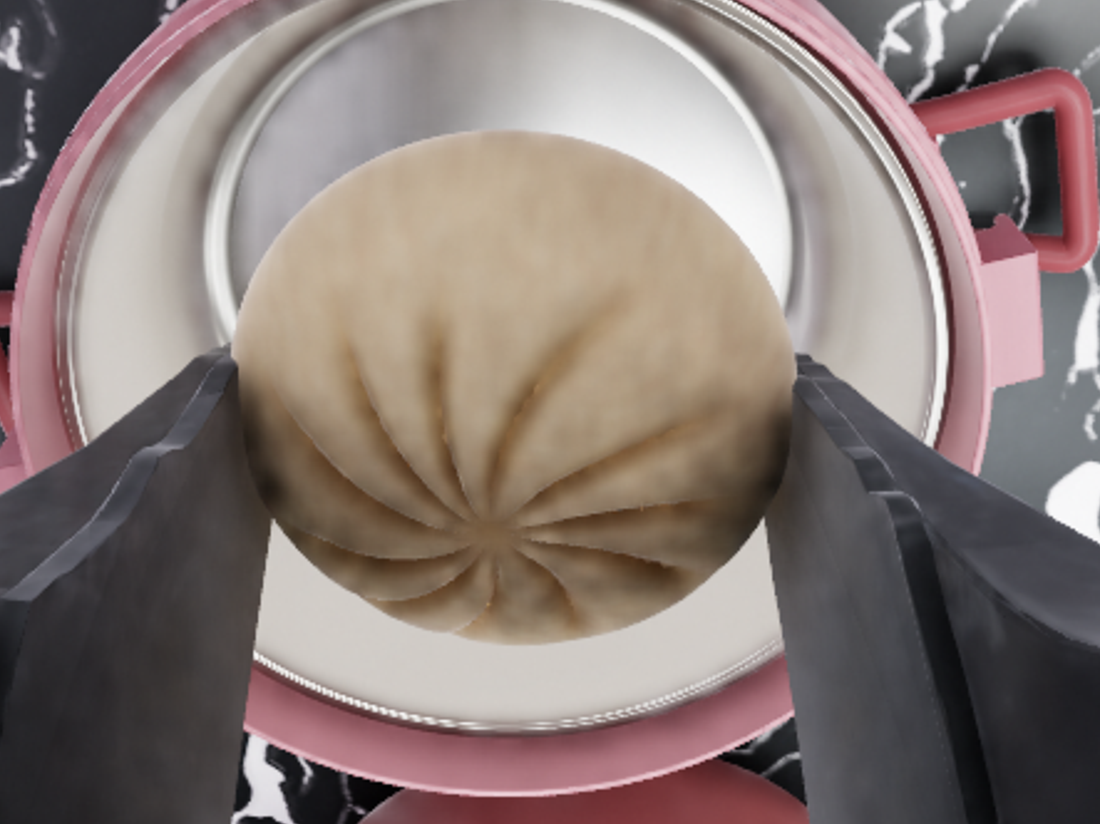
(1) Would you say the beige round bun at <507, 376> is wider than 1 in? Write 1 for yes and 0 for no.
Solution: 1
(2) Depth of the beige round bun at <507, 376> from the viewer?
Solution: 4.5 in or so.
